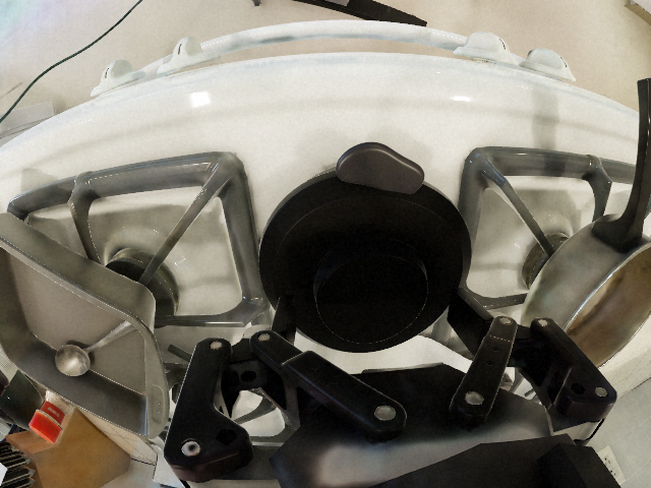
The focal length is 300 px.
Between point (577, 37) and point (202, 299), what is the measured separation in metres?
1.671

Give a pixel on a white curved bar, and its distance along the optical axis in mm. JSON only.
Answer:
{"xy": [399, 33], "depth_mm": 254}

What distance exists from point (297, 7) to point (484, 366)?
1.122 meters

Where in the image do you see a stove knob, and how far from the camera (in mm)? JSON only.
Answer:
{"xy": [484, 46], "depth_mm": 186}

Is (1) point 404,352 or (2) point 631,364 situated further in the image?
(2) point 631,364

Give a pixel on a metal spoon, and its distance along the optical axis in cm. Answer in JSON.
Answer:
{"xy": [76, 362], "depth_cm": 23.2}

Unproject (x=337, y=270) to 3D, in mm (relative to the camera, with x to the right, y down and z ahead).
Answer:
(6, 14, 153)

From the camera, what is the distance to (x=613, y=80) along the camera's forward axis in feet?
2.691

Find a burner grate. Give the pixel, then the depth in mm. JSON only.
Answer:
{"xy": [128, 179], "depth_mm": 169}

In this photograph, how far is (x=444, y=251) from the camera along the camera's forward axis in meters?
0.162

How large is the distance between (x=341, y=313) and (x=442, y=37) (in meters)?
0.302

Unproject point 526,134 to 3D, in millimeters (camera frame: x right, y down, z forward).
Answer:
(141, -77, 166)

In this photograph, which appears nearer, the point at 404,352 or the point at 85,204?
the point at 85,204

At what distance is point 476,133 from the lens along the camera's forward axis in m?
0.167

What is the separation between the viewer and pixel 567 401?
6.2 centimetres

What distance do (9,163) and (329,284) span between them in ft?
0.997

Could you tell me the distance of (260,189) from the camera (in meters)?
0.187

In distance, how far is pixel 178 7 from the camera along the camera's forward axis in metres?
0.753

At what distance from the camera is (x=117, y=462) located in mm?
404

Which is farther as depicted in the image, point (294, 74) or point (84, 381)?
point (84, 381)

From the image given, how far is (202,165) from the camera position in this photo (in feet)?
0.552
